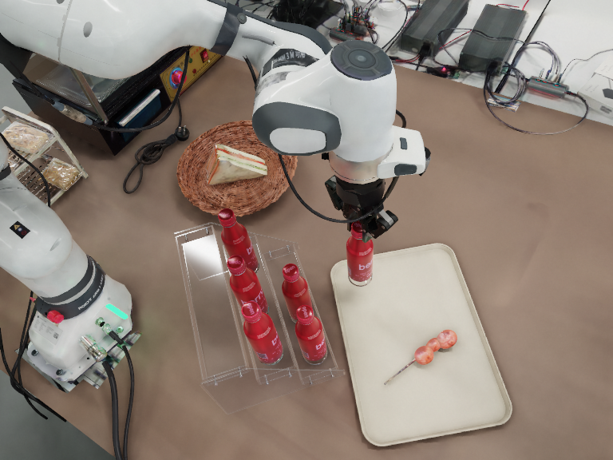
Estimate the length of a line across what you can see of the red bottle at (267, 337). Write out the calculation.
Real span ≈ 4.7 cm
Edge pixels: (251, 346), (277, 333)
Span in the image = √((277 - 251)² + (346 - 333)²) = 29 px
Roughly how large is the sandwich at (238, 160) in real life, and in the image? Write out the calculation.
Real span ≈ 13.5 cm
Edge pixels: (206, 165), (260, 157)
Span in the image = √((260 - 206)² + (165 - 157)²) = 55 px
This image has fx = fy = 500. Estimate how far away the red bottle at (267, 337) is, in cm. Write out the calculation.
Depth = focal length · real span / span in the image = 500 · 4.7 / 29 = 81.0 cm
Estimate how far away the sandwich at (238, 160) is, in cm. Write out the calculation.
Depth = focal length · real span / span in the image = 500 · 13.5 / 55 = 122.7 cm
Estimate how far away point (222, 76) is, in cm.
149.4
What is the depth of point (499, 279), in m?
1.03
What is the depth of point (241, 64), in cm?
151.7
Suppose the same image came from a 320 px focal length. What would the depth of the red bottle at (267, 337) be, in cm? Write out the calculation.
Depth = focal length · real span / span in the image = 320 · 4.7 / 29 = 51.9 cm
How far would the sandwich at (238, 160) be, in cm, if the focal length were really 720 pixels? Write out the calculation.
Depth = focal length · real span / span in the image = 720 · 13.5 / 55 = 176.7 cm
